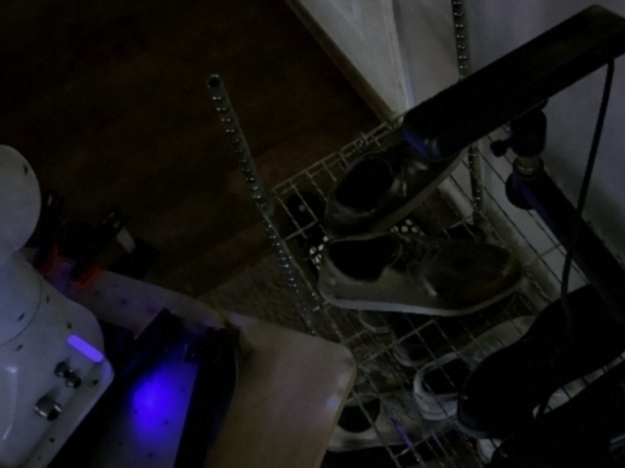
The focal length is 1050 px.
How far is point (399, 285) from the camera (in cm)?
145.0
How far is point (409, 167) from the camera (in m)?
1.536
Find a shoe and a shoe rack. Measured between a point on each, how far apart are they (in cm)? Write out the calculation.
Shoe: pixel (374, 284), depth ≈ 145.0 cm
Shoe rack: pixel (267, 214), depth ≈ 165.8 cm
Gap in the image plane ≈ 18.8 cm
Depth gap = 165.8 - 145.0 = 20.8 cm
Distance = √(gap in the image plane² + depth gap²) = √(18.8² + 20.8²) = 28.0 cm
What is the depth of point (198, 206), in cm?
237.5
